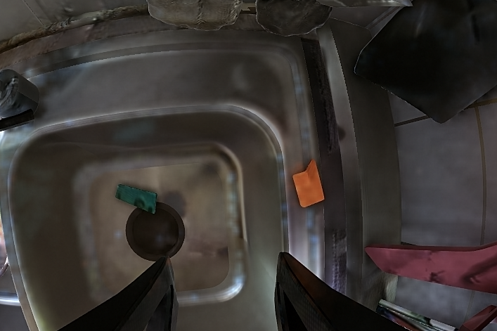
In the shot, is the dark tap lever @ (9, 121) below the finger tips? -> no
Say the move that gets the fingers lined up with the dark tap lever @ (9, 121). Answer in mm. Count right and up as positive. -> (-211, 63)
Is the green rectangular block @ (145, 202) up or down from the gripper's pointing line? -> down
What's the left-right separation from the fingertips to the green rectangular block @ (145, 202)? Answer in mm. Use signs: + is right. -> -122
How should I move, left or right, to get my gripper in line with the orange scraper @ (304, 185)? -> right
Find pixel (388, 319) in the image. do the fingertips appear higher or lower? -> higher
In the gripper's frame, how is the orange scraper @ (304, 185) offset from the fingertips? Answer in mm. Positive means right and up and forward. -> (85, -32, 147)
